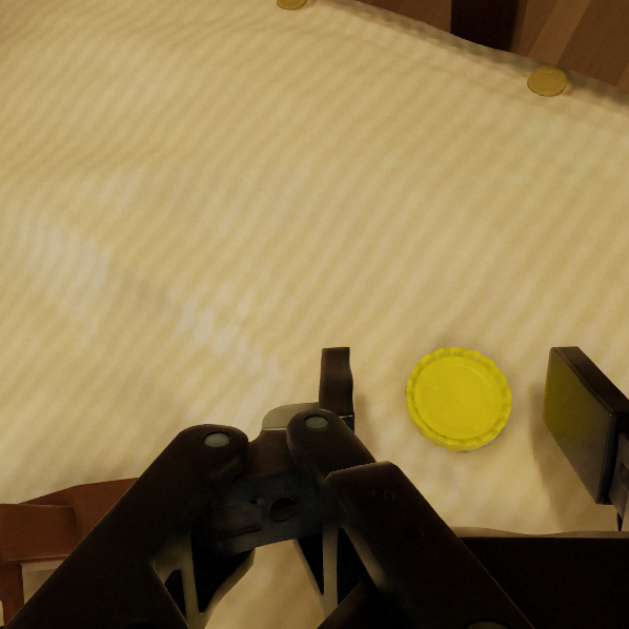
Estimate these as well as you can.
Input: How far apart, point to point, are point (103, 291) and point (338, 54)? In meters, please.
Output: About 0.132 meters, straight-line.
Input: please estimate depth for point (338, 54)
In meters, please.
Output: Roughly 0.254 meters.
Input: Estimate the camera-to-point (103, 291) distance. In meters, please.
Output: It's 0.242 meters away.
